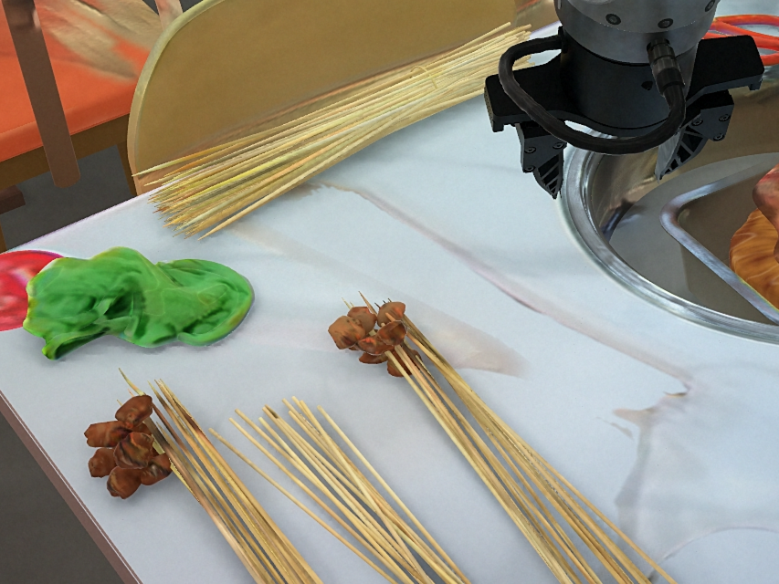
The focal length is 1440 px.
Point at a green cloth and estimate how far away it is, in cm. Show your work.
Pixel: (187, 309)
Edges: (28, 308), (252, 287)
Span in pixels = sqrt((252 - 28)**2 + (308 - 287)**2) = 225 px
Actual span ~ 15.8 cm
Distance from the camera = focal length * actual span / span in pixels = 1440 * 15.8 / 225 = 101.1 cm
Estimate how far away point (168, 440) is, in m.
0.918
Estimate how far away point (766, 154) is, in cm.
127.8
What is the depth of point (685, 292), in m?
1.130
